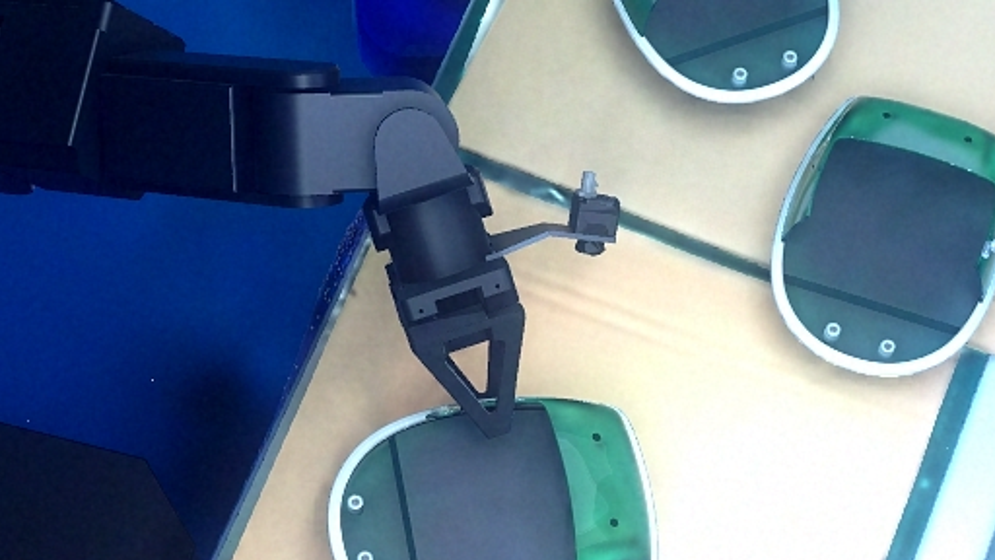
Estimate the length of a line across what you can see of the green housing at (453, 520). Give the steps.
Real size: about 19.0 cm
Edges: (328, 539), (652, 492)
Apparent size = sqrt((652 - 328)^2 + (539 - 492)^2) = 327 px
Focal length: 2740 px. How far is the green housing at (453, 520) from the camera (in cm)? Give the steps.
Distance from the camera = focal length * real size / apparent size = 2740 * 19.0 / 327 = 159.2 cm
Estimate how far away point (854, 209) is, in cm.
173.7
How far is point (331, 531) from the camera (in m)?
1.594
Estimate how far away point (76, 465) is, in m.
2.250
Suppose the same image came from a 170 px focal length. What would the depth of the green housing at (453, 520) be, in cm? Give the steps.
Distance from the camera = focal length * real size / apparent size = 170 * 19.0 / 327 = 9.9 cm
